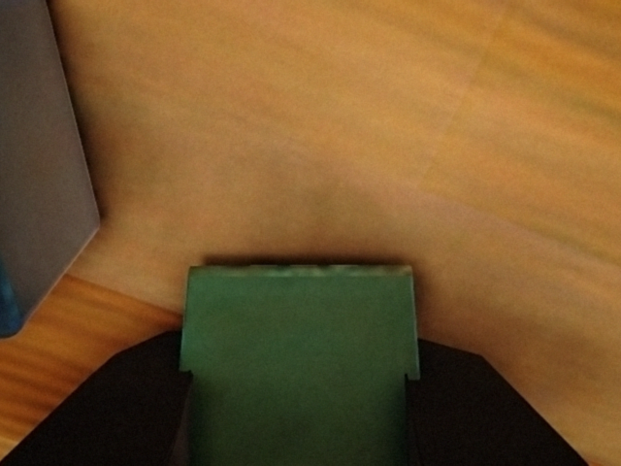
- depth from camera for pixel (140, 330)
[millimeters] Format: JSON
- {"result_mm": 97}
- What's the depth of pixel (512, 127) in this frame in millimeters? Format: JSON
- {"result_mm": 85}
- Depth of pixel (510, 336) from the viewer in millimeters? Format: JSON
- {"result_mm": 97}
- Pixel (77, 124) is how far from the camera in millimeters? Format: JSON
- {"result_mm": 86}
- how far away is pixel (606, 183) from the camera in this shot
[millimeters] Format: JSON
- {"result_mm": 88}
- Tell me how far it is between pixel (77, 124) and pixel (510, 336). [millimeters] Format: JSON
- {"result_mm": 65}
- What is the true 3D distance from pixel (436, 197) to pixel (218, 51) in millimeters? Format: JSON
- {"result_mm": 33}
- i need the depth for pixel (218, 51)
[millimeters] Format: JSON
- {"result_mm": 82}
